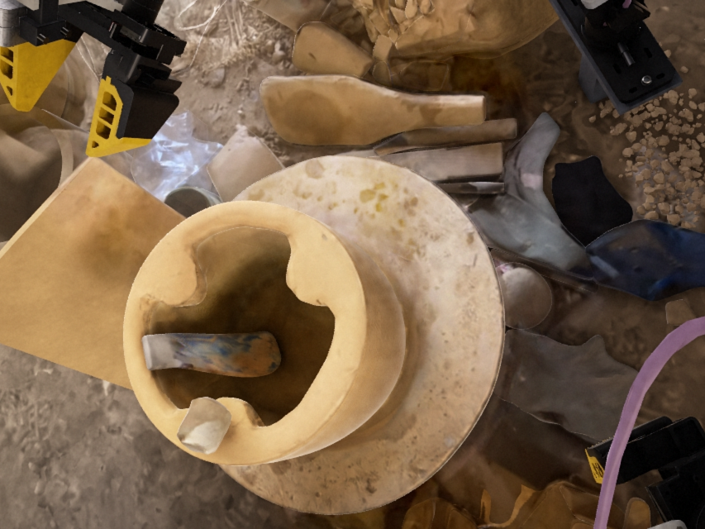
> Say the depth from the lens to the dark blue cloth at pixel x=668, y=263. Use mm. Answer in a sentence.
From the viewpoint of this photo, the dark blue cloth at pixel x=668, y=263 is 917 millimetres away.
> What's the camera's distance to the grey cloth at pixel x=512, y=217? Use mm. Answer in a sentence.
Along the camera's viewing axis, the grey cloth at pixel x=512, y=217 is 959 millimetres out.
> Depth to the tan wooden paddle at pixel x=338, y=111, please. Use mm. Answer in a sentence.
The scene depth at the tan wooden paddle at pixel x=338, y=111 is 1027 millimetres.
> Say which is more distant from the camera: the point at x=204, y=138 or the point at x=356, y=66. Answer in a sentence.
Between the point at x=204, y=138 and the point at x=356, y=66, the object deeper in the scene is the point at x=204, y=138.
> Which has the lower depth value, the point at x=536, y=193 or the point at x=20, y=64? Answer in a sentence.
Measured from the camera, the closer of the point at x=536, y=193 and the point at x=20, y=64 is the point at x=20, y=64.
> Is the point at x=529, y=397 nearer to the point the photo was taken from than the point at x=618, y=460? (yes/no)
No.
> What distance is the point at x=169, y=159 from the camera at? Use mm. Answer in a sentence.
The camera sees the point at x=169, y=159 at a depth of 1074 millimetres.
